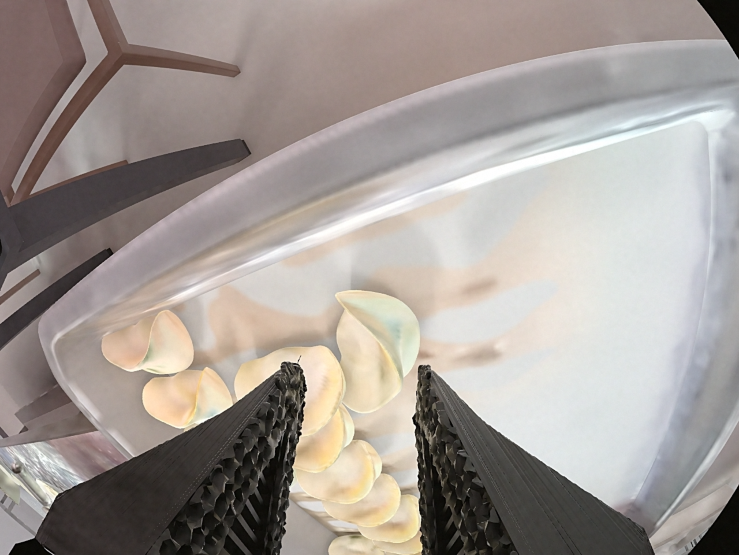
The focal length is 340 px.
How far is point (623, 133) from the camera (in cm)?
8.2
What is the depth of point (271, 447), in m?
0.066
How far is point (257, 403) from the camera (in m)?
0.067
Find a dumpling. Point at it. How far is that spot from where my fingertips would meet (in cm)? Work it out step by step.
Where the fingertips would meet: pixel (359, 382), depth ≈ 9.9 cm
Dumpling: pixel (373, 343), depth ≈ 11.7 cm
Ahead = object depth − fingertip depth = 11.7 − 9.9 = 1.8 cm
Right of the fingertips ≈ 0.5 cm
Down from the fingertips ≈ -0.8 cm
Straight-line distance = √(ahead² + right² + down²) = √(1.8² + 0.5² + (-0.8)²) = 2.0 cm
